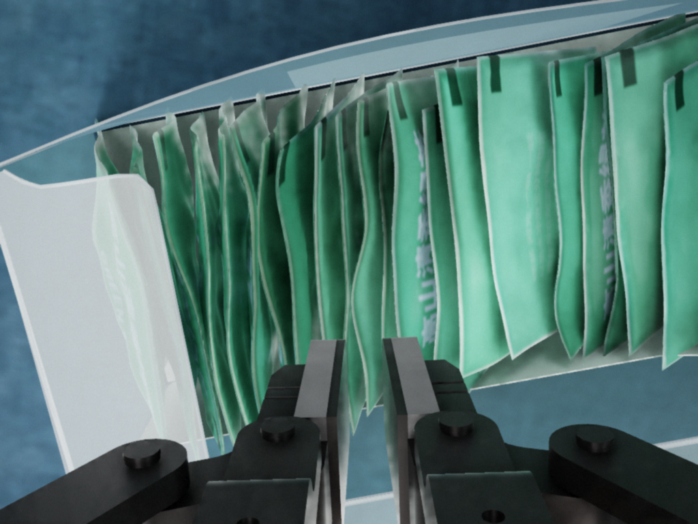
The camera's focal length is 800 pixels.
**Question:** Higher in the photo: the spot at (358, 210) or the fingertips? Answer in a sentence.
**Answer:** The spot at (358, 210) is higher in the photo.

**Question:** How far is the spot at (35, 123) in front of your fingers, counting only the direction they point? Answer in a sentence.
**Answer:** That'd be 13.0 centimetres.

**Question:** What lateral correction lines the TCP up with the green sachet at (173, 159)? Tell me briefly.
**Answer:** Approximately 4.8 centimetres to the left.

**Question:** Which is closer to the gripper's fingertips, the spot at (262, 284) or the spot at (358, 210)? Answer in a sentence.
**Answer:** That's the spot at (262, 284).

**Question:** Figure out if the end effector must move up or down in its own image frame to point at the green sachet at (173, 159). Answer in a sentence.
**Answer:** Move the hand up.

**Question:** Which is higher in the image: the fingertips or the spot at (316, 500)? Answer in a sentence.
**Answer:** The fingertips are higher in the image.

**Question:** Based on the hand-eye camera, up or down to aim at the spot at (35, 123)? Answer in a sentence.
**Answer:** Go up to aim at the spot at (35, 123).

